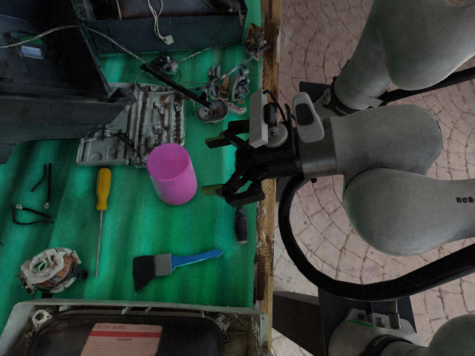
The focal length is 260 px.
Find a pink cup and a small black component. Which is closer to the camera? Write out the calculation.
Pink cup: at (167, 156), depth ≈ 55.2 cm
Small black component: at (171, 65), depth ≈ 76.0 cm
Compare the depths: 55.2 < 76.0
Closer to the camera: pink cup
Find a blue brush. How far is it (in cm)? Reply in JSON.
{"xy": [147, 265], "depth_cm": 59.0}
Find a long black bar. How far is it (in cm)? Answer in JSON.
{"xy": [158, 76], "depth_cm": 72.8}
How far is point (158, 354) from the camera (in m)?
0.42
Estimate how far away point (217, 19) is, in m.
0.75
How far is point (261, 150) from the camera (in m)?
0.38
